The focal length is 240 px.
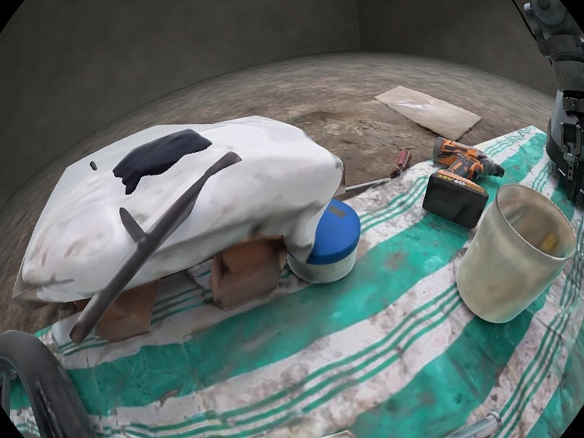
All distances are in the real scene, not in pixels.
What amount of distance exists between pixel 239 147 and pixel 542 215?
351 millimetres

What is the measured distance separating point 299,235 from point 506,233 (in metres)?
0.20

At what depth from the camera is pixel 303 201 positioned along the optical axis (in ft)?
0.58

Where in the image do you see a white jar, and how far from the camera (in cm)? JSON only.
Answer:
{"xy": [321, 271], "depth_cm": 26.7}

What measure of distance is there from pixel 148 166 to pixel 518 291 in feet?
1.27

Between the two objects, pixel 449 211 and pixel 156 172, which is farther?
pixel 449 211

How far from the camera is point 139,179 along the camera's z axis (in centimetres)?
18.9

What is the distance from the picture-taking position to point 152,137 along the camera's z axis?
1.052 ft

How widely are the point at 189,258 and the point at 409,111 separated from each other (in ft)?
2.59

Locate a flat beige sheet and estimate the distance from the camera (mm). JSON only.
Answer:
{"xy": [426, 113], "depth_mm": 647}

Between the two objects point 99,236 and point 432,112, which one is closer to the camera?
point 99,236

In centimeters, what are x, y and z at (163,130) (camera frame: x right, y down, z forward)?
(-21.4, -14.7, 33.8)

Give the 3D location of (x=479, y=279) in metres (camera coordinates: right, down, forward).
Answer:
(0.200, 0.065, 0.194)

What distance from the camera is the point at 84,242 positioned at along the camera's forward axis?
4.71 inches

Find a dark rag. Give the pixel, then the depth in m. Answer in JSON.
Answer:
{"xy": [150, 157], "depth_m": 0.216}

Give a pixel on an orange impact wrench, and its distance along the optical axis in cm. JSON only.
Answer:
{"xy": [456, 192], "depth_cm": 29.4}

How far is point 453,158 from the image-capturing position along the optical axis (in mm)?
402

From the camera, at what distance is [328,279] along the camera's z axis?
0.28 m

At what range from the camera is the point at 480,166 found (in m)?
0.36

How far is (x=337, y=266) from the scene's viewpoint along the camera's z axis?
0.27m

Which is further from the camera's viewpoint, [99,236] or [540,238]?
[540,238]
